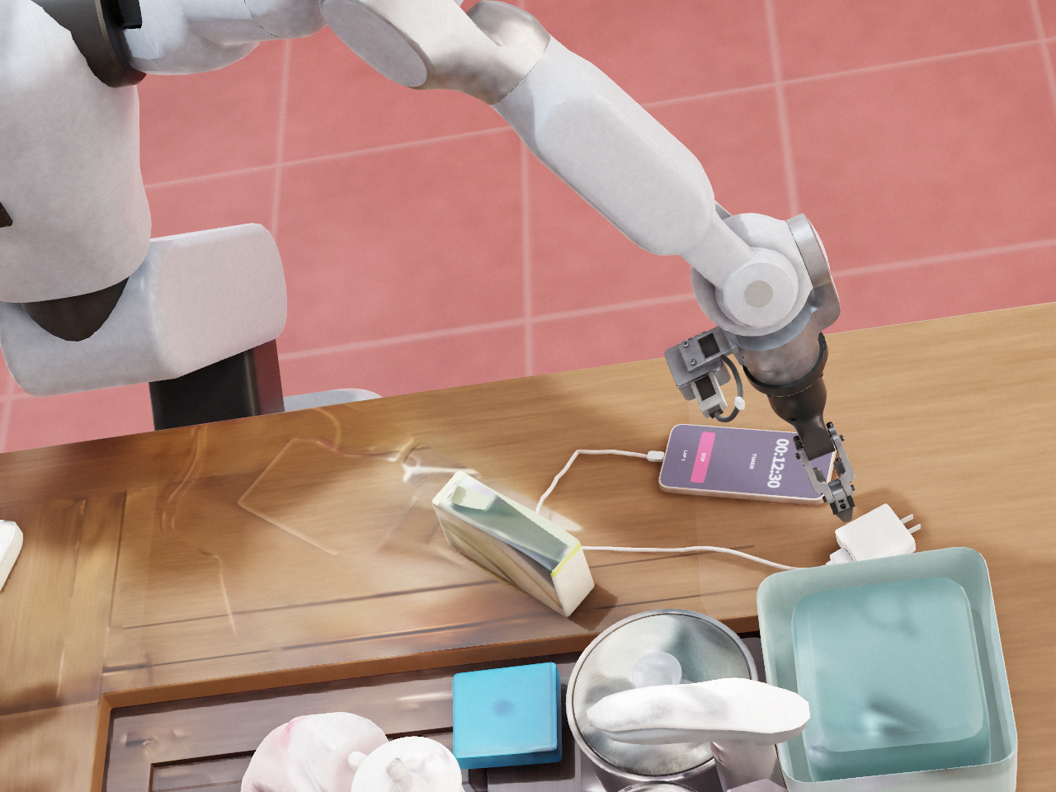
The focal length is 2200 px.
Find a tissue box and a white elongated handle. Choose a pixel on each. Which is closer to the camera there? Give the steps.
Tissue box: at (469, 505), depth: about 201.9 cm
White elongated handle: at (780, 710), depth: about 172.3 cm
Compare the depths: 172.3 < 201.9
Closer to the camera: white elongated handle
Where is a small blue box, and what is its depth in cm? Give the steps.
Location: (492, 700)
Edge pixels: (452, 720), (560, 711)
Span in pixels = sqrt((560 - 452)^2 + (720 - 711)^2) = 108 px
True span: about 9.8 cm
Distance = focal length * true span / span in pixels = 2200 * 9.8 / 108 = 199.6 cm
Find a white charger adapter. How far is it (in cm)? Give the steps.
Location: (881, 537)
Edge pixels: (836, 537), (920, 525)
Span in pixels = sqrt((920 - 836)^2 + (537 - 525)^2) = 85 px
True span: about 7.6 cm
Distance = focal length * true span / span in pixels = 2200 * 7.6 / 85 = 196.7 cm
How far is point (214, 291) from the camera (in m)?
2.346
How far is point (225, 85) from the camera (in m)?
3.634
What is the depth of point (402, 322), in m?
3.230
